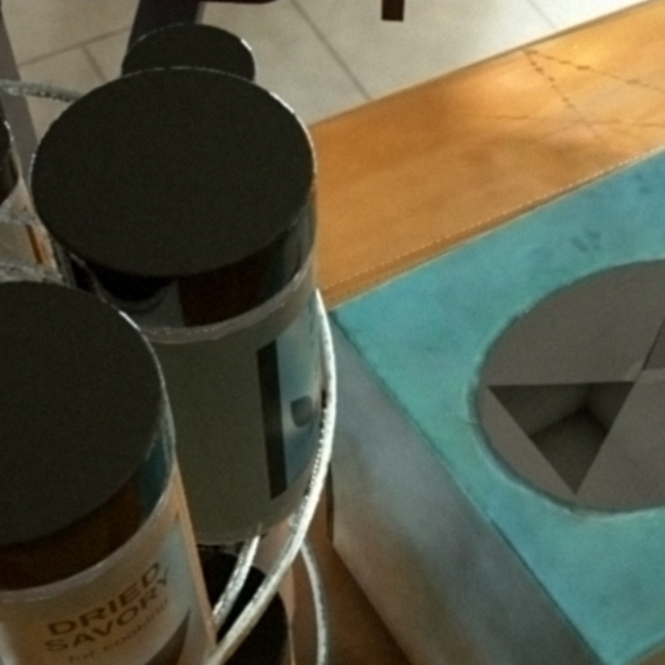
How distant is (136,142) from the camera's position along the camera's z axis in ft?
0.665

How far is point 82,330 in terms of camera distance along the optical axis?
0.181 metres

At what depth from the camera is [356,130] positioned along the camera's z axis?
1.749 feet

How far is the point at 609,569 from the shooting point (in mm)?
272

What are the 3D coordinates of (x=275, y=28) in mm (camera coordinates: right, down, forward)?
(-81, -436, 1884)

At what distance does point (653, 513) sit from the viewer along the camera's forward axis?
0.280 m

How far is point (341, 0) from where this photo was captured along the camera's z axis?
192.0cm

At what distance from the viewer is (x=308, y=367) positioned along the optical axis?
22.9cm

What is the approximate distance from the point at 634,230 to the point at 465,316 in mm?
53

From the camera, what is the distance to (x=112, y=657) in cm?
19.8

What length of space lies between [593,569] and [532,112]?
305 millimetres

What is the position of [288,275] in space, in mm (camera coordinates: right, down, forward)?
(-7, -9, 200)

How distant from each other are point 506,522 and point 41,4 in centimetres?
177.5

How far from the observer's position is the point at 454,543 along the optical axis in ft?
1.009

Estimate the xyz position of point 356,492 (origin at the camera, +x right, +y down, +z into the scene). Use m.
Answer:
(0.007, 0.046, 0.362)

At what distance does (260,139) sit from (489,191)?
12.60 inches

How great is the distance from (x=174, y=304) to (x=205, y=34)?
0.259 meters
